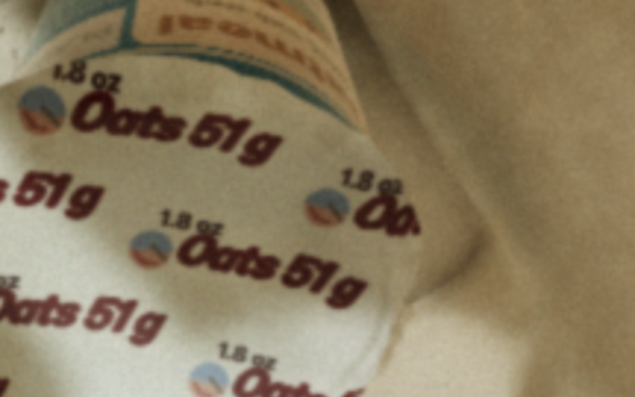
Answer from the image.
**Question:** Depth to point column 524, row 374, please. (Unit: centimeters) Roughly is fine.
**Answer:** 30 centimeters

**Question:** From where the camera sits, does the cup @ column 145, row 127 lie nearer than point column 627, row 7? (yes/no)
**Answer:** no

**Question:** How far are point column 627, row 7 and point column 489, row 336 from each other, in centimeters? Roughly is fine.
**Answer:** 18 centimeters

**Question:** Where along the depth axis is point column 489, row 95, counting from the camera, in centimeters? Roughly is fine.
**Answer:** 22 centimeters

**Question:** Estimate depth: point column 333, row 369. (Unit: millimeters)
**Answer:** 237 millimeters

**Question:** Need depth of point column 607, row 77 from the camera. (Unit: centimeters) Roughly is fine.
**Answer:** 16 centimeters

